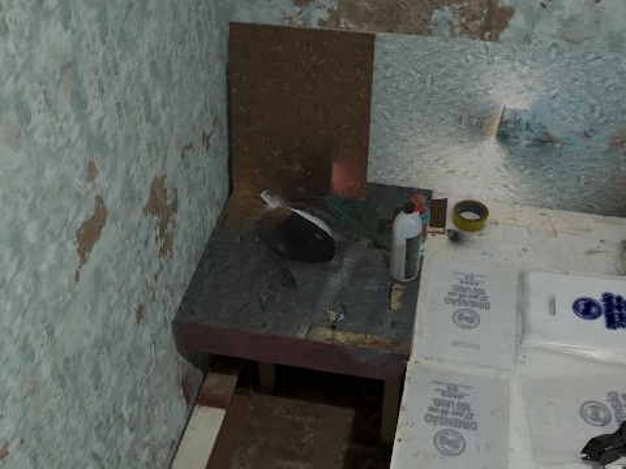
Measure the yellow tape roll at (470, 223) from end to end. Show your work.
True size ≈ 12.1 cm
Endpoints: (452, 215), (489, 215)
Size in the image = 489 − 452 = 37 px
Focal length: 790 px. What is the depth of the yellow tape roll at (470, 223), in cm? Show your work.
Distance from the camera = focal length × true size / size in the image = 790 × 12.1 / 37 = 258.4 cm
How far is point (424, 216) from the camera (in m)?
2.440
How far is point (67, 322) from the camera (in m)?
1.764
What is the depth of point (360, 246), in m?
2.596
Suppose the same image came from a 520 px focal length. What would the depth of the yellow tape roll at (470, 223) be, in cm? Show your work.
Distance from the camera = focal length × true size / size in the image = 520 × 12.1 / 37 = 170.1 cm
